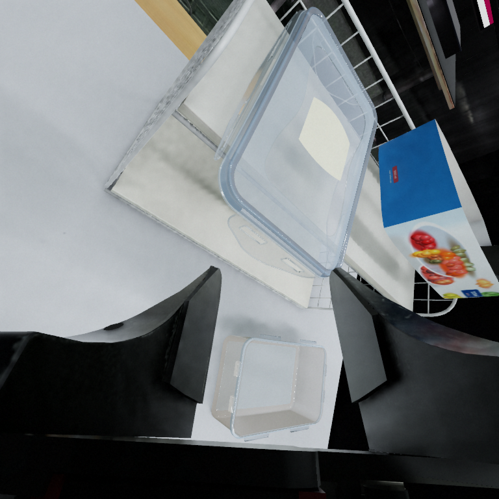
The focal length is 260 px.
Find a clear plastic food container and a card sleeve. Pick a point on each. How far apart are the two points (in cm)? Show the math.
Clear plastic food container: at (252, 406), depth ≈ 40.8 cm
Card sleeve: at (449, 255), depth ≈ 21.6 cm
Offset in the image plane ≈ 29.3 cm
Depth offset = 40.8 - 21.6 = 19.2 cm
Distance = √(offset in the image plane² + depth offset²) = √(29.3² + 19.2²) = 35.0 cm
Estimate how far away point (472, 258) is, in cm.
21.3
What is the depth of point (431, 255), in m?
0.221
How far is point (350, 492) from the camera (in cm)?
6.1
